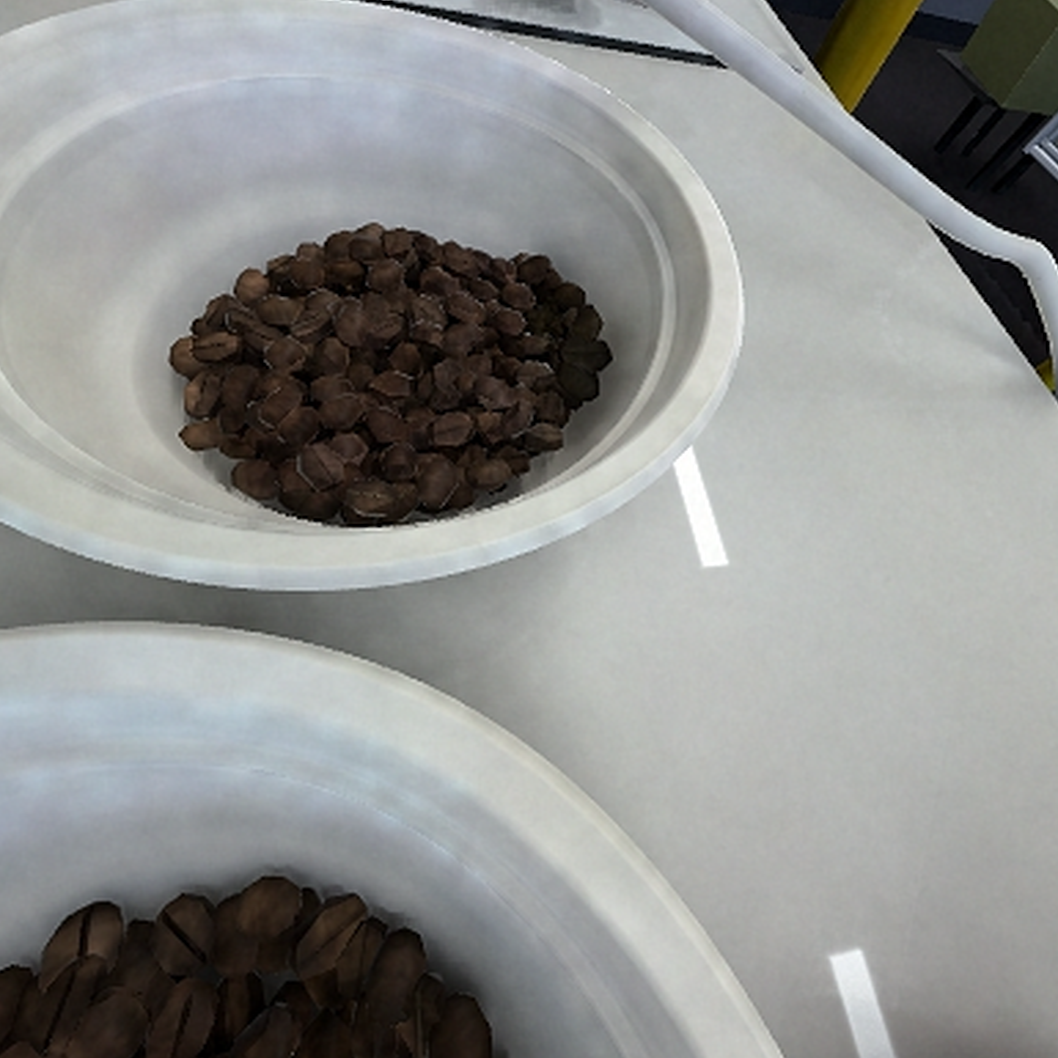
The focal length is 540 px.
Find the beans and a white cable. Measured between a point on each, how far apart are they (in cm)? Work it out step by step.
Beans: pixel (504, 427), depth ≈ 11.2 cm
White cable: pixel (688, 6), depth ≈ 12.9 cm
Difference across the image ≈ 11.1 cm
Depth difference = 12.9 - 11.2 = 1.7 cm
Straight-line distance = √(difference across the image² + depth difference²) = √(11.1² + 1.7²) = 11.2 cm
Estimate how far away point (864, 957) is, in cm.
10.2
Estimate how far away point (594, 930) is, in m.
0.056
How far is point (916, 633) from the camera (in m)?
0.139
